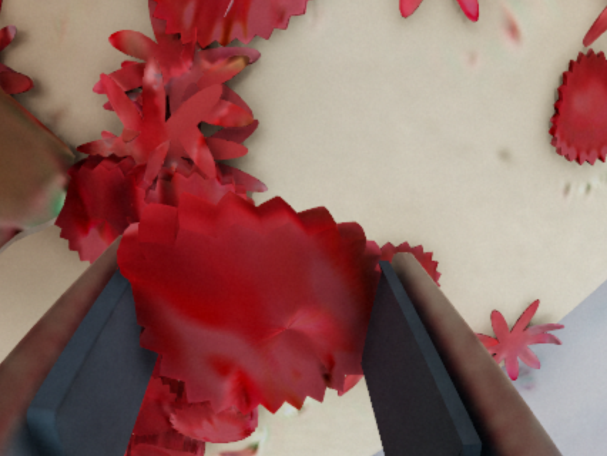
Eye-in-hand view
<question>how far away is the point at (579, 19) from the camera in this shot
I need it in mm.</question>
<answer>143 millimetres.</answer>
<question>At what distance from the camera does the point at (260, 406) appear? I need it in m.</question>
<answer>Roughly 0.260 metres from the viewpoint.</answer>
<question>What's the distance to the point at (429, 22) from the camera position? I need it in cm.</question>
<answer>Approximately 14.6 centimetres.</answer>
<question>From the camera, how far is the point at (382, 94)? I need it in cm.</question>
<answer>Somewhere near 16.1 centimetres.</answer>
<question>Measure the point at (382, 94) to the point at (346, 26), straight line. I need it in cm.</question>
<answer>Looks like 2.8 centimetres.</answer>
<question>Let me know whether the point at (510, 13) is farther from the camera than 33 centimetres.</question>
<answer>no</answer>
